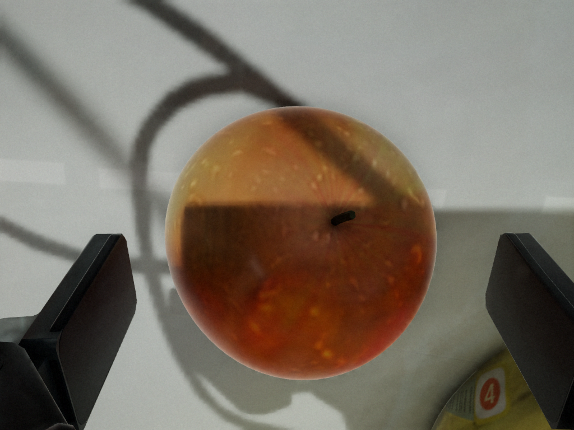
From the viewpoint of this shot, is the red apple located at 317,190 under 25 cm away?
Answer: Yes.
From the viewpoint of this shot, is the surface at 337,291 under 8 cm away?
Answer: No.
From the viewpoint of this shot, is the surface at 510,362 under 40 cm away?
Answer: Yes.
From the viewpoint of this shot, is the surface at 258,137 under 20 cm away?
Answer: Yes.
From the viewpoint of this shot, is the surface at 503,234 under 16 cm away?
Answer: Yes.
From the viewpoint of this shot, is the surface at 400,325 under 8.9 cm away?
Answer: No.
